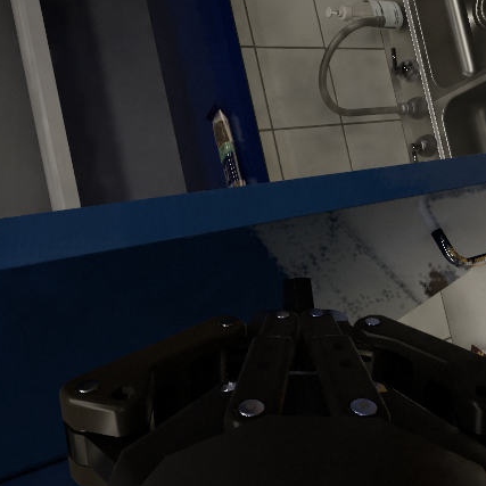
the point at (3, 460) vertical misalignment, end effector frame: 209 mm down
the point at (446, 283) left/right of gripper: right
the point at (3, 460) left/right of gripper: left
fingers to the point at (3, 460) forward along the gripper's pointing direction: 143 mm
forward gap from fingertips along the gripper's pointing direction to the point at (446, 283): 260 mm
